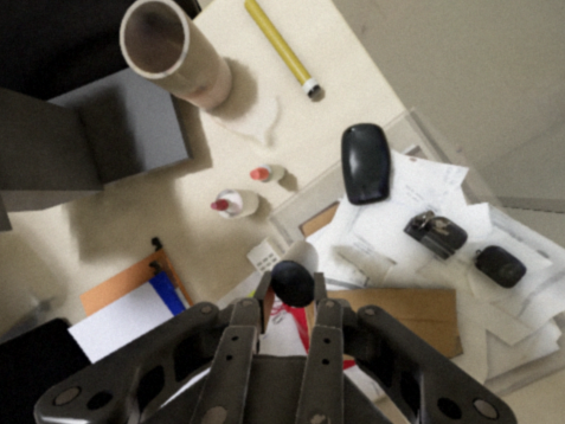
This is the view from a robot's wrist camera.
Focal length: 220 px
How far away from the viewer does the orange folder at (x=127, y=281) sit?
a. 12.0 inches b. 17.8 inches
b.

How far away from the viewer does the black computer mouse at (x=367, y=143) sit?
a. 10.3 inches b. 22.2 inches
a.

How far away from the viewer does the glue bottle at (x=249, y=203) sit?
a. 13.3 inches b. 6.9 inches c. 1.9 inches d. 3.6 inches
a.

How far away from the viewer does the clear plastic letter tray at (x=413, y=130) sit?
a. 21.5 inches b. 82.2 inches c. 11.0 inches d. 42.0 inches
c.

